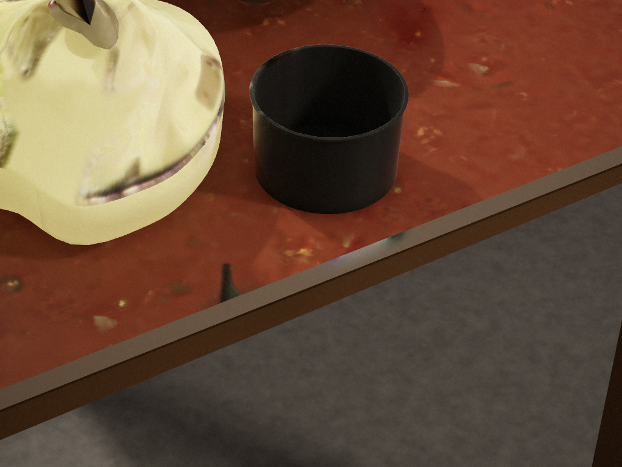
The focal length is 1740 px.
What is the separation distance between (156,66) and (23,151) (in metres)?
0.119

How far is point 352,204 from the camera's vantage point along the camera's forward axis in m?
1.224

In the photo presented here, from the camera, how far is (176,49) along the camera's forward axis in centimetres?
125.5

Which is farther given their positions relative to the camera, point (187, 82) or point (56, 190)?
point (187, 82)

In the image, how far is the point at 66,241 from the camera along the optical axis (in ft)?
3.823

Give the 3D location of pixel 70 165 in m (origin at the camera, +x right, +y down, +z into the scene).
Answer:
(-0.160, -0.045, 1.156)

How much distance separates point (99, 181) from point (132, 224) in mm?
40

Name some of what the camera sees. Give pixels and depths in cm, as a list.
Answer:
- black open container [339,123]: 130.1 cm

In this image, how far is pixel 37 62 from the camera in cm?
120.8

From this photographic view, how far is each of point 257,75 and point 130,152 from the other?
0.118 metres

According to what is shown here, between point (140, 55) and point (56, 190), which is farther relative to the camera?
point (140, 55)

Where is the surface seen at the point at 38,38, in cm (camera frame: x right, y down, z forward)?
(-19.3, -13.8, 122.8)

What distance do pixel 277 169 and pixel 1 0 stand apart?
263 millimetres

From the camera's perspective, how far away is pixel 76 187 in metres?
1.144

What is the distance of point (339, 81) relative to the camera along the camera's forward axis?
1.277 metres

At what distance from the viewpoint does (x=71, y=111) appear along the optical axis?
1.184 metres

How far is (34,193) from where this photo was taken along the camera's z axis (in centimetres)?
115.1
